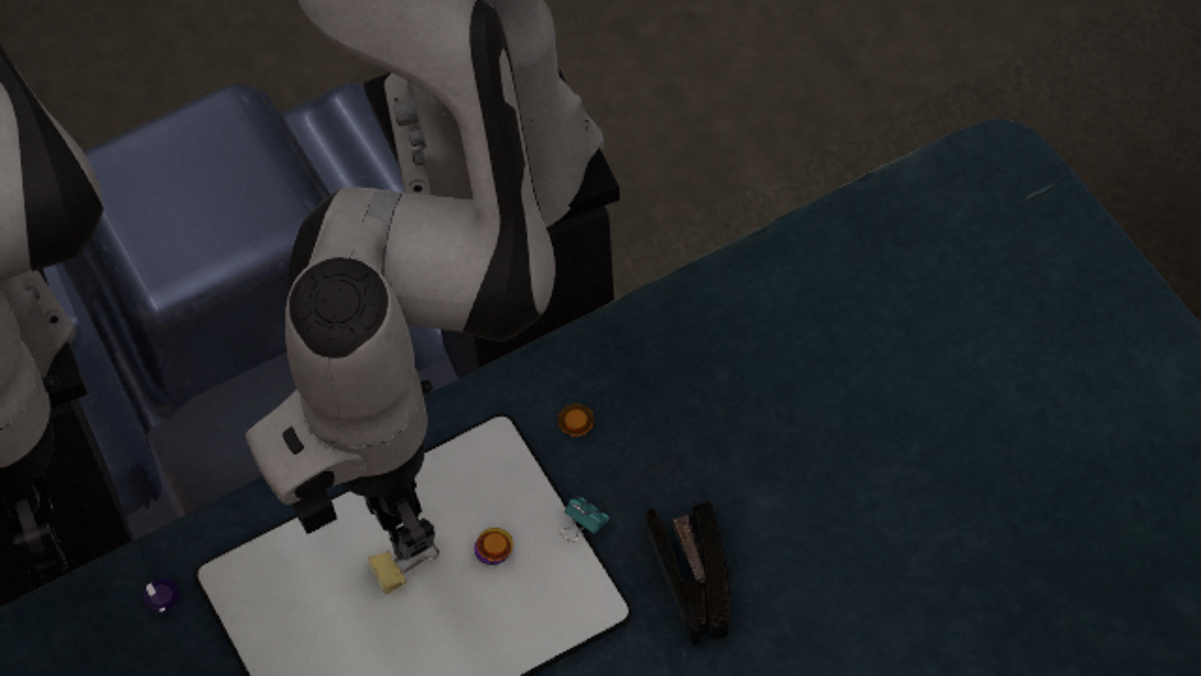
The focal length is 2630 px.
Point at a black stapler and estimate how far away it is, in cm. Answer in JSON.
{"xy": [702, 547], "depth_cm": 214.9}
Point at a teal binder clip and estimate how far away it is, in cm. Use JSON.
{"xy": [593, 522], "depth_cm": 217.8}
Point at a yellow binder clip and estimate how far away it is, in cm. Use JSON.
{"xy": [387, 577], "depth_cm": 215.7}
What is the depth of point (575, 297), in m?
2.449
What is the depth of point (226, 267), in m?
2.307
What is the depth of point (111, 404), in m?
2.657
